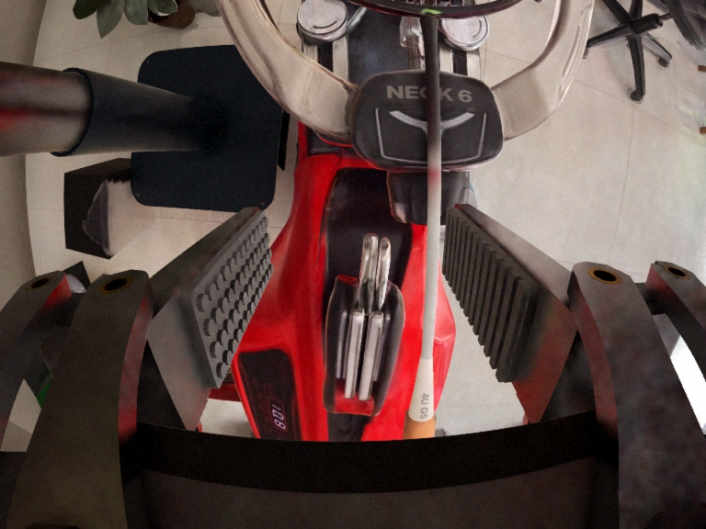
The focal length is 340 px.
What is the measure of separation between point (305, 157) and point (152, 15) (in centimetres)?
116.0

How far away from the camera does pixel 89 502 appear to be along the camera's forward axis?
0.013 metres

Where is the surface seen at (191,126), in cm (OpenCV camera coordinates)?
(-40.3, -34.5, 73.8)

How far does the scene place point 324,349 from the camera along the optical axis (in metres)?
0.379

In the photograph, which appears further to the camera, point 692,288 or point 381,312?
point 381,312

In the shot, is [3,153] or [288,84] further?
[3,153]

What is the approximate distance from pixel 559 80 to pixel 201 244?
22.3 centimetres

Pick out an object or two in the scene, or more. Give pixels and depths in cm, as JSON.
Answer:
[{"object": "black swivel stool", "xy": [638, 28], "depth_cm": 81.6}]

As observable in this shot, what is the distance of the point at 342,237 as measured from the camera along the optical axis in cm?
36.5

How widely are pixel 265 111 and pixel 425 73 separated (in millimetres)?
869

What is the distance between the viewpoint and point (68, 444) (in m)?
0.017

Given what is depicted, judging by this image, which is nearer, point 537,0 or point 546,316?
point 546,316

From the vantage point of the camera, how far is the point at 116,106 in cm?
43.9

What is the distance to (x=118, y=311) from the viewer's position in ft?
0.116

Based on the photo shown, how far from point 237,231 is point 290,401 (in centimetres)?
42.7

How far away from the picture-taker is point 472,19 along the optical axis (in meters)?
0.274

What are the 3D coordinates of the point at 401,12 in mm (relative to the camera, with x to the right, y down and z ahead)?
(26, -135, 147)

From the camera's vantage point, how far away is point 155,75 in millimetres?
859
